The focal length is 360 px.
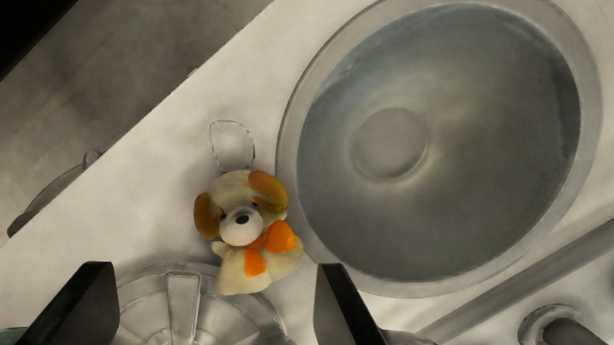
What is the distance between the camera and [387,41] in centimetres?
22.1

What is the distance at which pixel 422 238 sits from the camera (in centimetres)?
25.6

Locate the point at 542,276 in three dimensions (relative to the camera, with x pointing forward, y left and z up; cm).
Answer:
(22.3, -12.6, -6.1)

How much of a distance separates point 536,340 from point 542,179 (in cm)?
9.1

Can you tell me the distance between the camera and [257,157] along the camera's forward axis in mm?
190

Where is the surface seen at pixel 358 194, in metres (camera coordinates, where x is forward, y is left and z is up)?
(0.265, -0.031, -0.017)

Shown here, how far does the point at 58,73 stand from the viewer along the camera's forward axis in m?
0.536

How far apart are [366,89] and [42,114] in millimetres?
564

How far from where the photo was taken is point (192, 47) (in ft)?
1.865

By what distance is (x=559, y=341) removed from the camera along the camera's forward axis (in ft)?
0.690

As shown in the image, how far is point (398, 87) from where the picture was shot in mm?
254

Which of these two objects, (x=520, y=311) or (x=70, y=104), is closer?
(x=520, y=311)

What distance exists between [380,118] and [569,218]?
4.69 inches

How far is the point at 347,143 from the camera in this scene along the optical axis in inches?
10.23

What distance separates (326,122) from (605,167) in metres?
0.147

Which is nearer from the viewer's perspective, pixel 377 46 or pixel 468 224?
pixel 377 46

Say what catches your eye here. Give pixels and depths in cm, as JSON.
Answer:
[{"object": "toy sink", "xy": [440, 175], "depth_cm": 27.1}]
